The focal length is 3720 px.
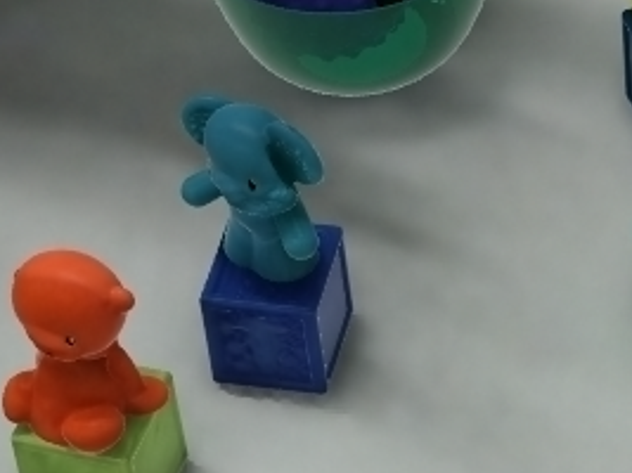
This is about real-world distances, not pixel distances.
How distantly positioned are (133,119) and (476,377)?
0.806 ft

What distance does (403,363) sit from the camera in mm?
1669

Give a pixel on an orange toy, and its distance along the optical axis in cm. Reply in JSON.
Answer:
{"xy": [79, 415], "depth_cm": 156.5}

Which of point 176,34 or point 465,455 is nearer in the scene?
point 465,455

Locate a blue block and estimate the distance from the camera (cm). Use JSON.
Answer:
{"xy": [289, 325], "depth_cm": 163.1}

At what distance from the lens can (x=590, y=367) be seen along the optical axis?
1656 millimetres

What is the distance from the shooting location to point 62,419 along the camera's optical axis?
157.0cm

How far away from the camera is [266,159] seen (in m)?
1.583

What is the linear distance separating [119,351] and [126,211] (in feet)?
0.662

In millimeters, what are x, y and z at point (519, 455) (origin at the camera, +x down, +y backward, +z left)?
(95, -1623, -89)

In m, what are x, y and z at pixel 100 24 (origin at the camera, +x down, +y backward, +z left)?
(-0.105, -1.854, 0.107)

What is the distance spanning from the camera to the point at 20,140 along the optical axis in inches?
70.80

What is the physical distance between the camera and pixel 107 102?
181.2cm

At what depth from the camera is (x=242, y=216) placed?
1.621 m

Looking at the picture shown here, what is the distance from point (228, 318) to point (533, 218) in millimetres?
171

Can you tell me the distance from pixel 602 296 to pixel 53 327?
28.0cm

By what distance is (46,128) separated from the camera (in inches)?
70.97
